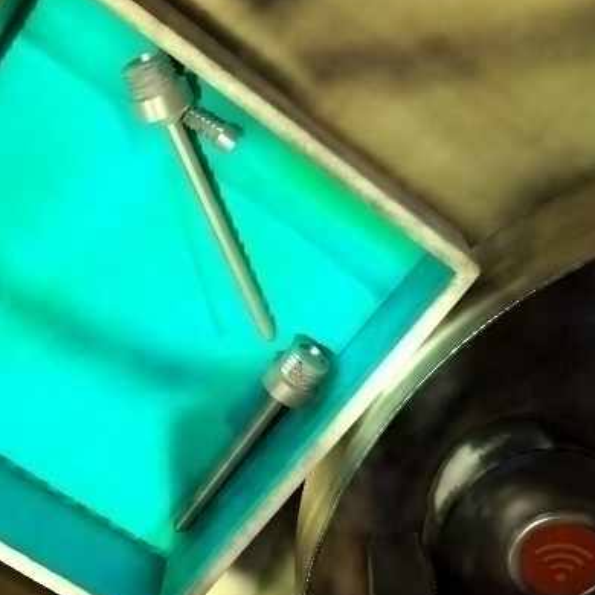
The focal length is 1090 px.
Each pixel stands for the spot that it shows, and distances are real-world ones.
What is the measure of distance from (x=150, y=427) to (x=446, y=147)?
60mm

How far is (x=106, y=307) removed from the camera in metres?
0.15

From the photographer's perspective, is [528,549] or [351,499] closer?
[528,549]

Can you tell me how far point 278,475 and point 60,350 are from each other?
3.7cm

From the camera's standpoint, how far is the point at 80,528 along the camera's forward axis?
0.16 m

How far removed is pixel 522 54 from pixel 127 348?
6.9cm

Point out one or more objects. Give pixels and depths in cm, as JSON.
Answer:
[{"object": "steel screw", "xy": [192, 118], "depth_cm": 14.2}]

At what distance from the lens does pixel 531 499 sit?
144 millimetres

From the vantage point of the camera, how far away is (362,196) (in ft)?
0.44

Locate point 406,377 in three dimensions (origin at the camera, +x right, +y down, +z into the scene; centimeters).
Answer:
(1.4, 1.0, 13.8)

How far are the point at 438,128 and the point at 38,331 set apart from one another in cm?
6.3

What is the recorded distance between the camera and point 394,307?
15.0 centimetres

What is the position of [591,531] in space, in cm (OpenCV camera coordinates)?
(3.9, 3.1, 14.4)

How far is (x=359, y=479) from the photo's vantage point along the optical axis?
167 millimetres

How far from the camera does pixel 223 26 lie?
14.3 centimetres

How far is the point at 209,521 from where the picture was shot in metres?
0.16

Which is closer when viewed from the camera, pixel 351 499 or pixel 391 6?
pixel 391 6
